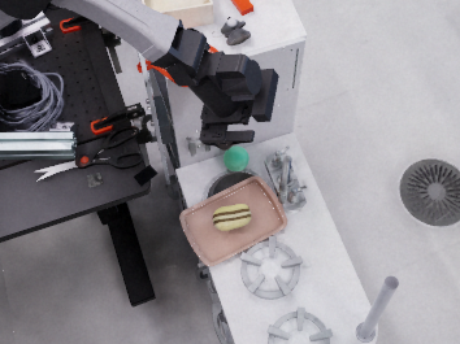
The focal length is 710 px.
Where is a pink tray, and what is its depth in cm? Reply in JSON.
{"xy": [198, 235], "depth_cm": 159.9}
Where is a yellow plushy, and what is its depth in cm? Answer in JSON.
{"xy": [228, 220], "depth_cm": 157.5}
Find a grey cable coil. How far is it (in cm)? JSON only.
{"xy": [18, 95], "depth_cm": 142.2}
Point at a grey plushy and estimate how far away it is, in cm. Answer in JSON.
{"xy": [237, 31], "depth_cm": 139.3}
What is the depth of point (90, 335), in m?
1.91
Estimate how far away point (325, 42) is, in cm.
245.5
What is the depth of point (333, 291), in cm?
156.4
